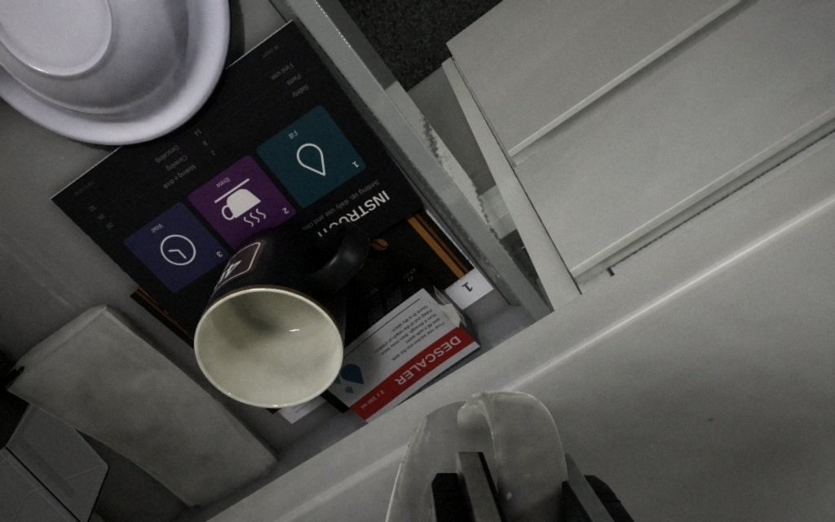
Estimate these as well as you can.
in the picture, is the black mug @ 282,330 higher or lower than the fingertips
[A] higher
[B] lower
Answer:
A
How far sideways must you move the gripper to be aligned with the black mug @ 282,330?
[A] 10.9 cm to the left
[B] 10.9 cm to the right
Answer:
A
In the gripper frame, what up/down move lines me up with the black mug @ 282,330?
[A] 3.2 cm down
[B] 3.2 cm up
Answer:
A
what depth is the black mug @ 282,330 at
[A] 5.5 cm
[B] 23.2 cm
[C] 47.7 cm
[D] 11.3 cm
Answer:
C
